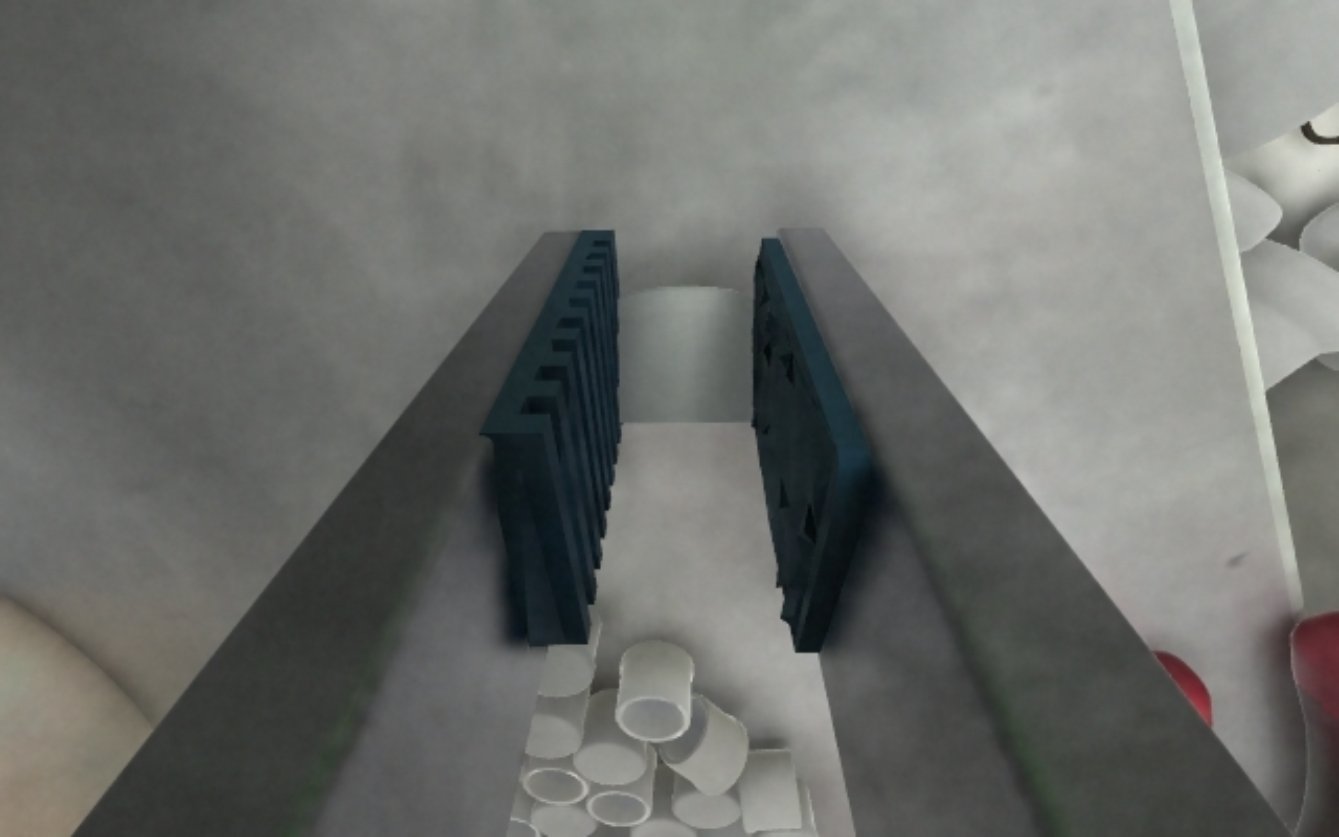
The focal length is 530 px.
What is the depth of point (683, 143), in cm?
8.9
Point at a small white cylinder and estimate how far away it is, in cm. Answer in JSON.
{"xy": [718, 760], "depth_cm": 14.1}
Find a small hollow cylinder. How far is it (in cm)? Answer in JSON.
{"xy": [660, 377], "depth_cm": 6.4}
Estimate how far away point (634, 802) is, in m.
0.163
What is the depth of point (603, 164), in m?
0.091
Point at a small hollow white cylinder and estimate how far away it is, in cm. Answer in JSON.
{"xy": [557, 783], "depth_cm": 16.0}
